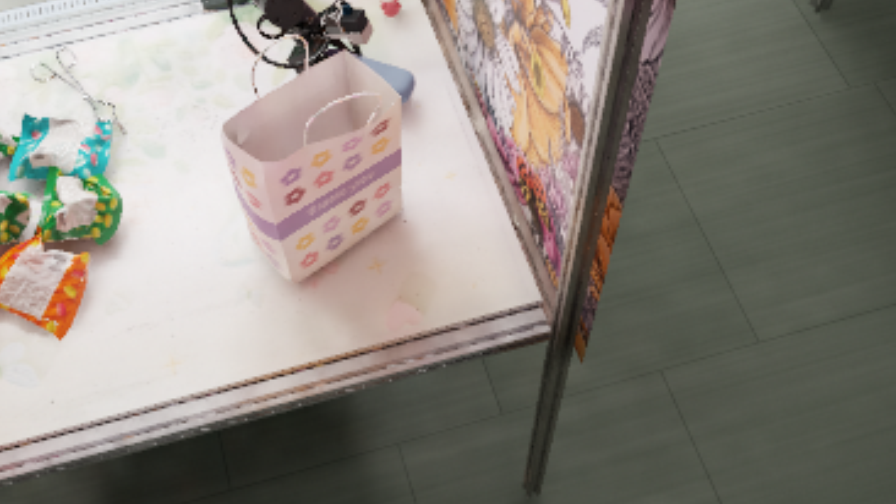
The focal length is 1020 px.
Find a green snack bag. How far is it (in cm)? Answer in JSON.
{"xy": [13, 216], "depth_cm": 151.0}
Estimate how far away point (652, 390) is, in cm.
223.0
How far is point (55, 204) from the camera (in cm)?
153.4
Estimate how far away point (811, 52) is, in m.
2.677
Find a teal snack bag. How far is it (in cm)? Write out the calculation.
Location: (42, 143)
Edges: (17, 148), (109, 155)
Span in pixels = √((109 − 17)² + (155 − 148)²) = 92 px
Actual span ≈ 15.0 cm
Depth = focal length × actual span / span in pixels = 1020 × 15.0 / 92 = 166.3 cm
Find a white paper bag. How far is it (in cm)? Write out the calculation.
Location: (299, 133)
Edges: (237, 197), (391, 87)
Span in pixels = √((391 − 237)² + (197 − 87)²) = 189 px
Actual span ≈ 25.3 cm
Depth = focal length × actual span / span in pixels = 1020 × 25.3 / 189 = 136.5 cm
